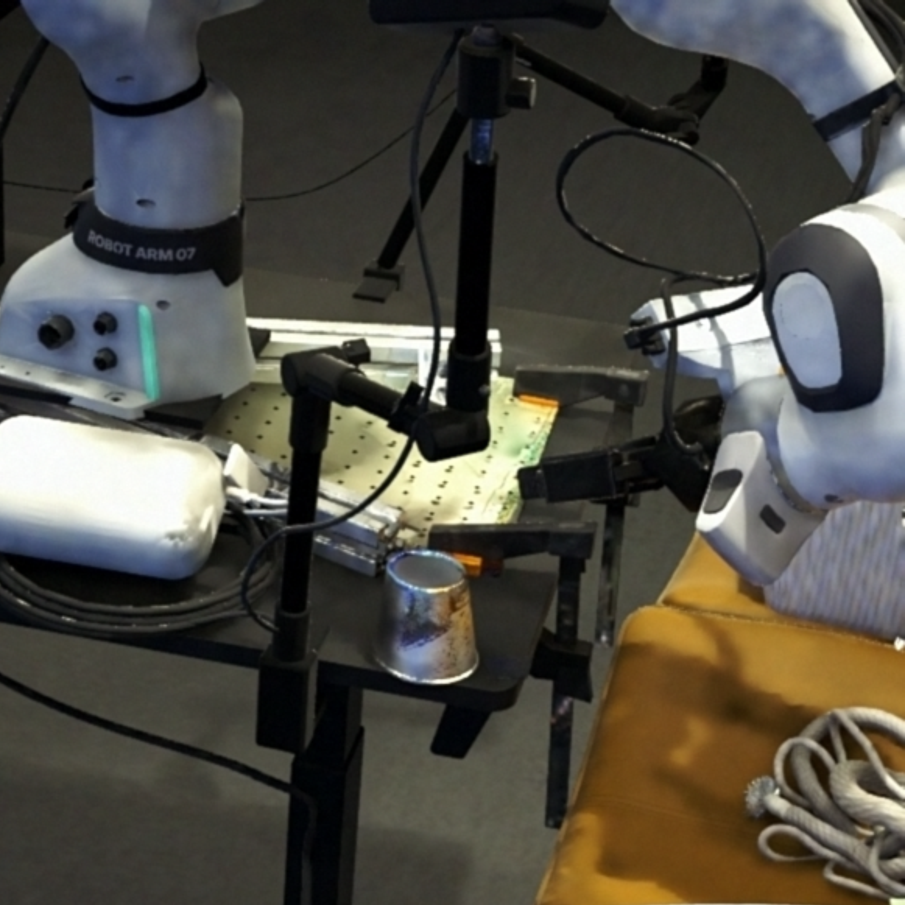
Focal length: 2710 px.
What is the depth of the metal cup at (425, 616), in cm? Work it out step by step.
Physical size ~ 9.4 cm
Opposite edges: (425, 550), (425, 684)
Size in the image = 684 - 550 = 134 px
Distance = focal length * physical size / size in the image = 2710 * 9.4 / 134 = 190.1 cm
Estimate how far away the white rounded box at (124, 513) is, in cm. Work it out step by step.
Physical size ~ 9.7 cm
Opposite edges: (117, 569), (136, 433)
Size in the image = sqrt((136 - 117)**2 + (569 - 433)**2) = 137 px
Distance = focal length * physical size / size in the image = 2710 * 9.7 / 137 = 191.9 cm
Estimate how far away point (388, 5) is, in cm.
145.6
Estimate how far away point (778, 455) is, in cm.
163.3
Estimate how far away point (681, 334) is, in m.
1.647
